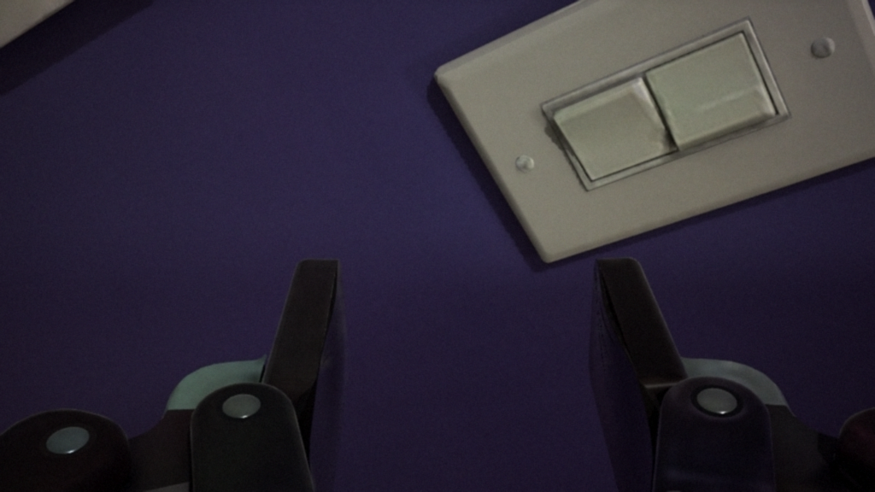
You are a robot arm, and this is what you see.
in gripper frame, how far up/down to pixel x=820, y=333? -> Down 0.095 metres
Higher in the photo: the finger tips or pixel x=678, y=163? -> Pixel x=678, y=163
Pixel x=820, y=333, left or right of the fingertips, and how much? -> Right 0.129 metres
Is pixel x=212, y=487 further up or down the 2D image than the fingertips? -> Down
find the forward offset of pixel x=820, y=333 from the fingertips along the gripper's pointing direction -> 0.154 metres
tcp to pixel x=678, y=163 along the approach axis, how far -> 0.149 metres
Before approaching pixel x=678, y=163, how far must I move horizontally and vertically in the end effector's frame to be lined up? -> Right 0.071 metres; down 0.030 metres
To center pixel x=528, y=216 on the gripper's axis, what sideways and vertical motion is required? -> Right 0.026 metres; down 0.056 metres
